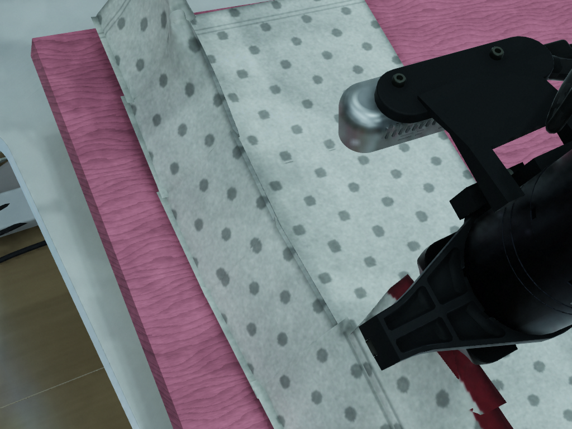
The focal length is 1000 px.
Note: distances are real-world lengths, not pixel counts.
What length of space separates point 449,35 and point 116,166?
0.305 m

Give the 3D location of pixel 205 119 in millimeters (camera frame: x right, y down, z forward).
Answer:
(-50, -59, 623)

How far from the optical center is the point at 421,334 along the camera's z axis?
39.2cm

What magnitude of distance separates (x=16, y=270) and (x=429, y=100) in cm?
120.6

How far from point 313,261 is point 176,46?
0.165m

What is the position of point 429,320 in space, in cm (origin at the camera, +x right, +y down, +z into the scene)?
(5.6, 4.2, 39.0)

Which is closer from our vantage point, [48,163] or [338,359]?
[338,359]

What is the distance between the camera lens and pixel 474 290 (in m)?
0.400

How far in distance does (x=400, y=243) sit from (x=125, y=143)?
198 millimetres

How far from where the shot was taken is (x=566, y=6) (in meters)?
0.859

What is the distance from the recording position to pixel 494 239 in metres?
0.383

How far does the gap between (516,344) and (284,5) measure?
30.8 centimetres

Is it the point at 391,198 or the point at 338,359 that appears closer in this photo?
the point at 338,359

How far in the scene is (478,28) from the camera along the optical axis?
817 mm

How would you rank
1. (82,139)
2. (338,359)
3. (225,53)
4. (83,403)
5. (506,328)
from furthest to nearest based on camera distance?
(83,403)
(225,53)
(82,139)
(338,359)
(506,328)

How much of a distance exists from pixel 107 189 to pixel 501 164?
343mm

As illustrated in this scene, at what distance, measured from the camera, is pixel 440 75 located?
393 mm

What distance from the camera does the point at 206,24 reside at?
736mm

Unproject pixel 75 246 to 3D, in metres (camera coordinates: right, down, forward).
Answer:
(-0.150, 0.023, 0.709)

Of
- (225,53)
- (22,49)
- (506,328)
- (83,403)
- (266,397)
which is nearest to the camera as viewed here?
(506,328)

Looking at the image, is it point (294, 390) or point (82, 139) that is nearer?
point (294, 390)

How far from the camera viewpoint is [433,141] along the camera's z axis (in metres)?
0.738

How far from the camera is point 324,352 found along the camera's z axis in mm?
562
